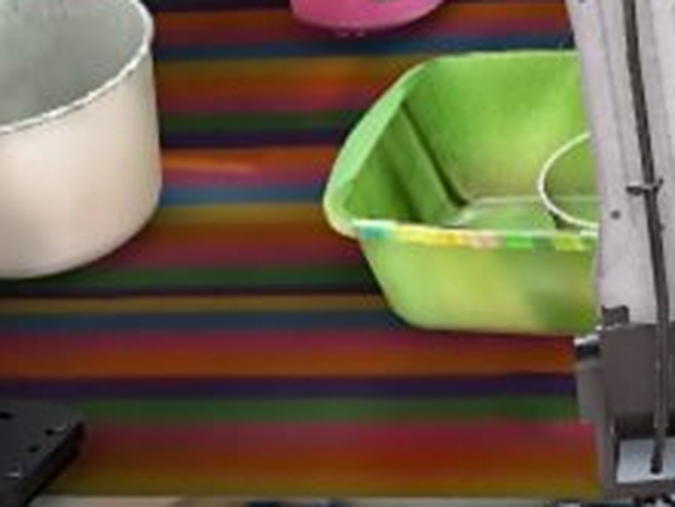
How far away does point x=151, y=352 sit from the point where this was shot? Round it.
1.9 meters
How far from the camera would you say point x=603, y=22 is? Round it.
1.5 meters
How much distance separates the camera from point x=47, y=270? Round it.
2.0 meters
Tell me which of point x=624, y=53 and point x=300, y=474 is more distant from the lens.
Point x=300, y=474
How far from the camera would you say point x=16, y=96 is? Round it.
2.1 meters
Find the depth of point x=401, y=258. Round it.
1.8 meters
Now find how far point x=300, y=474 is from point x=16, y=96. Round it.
0.4 meters
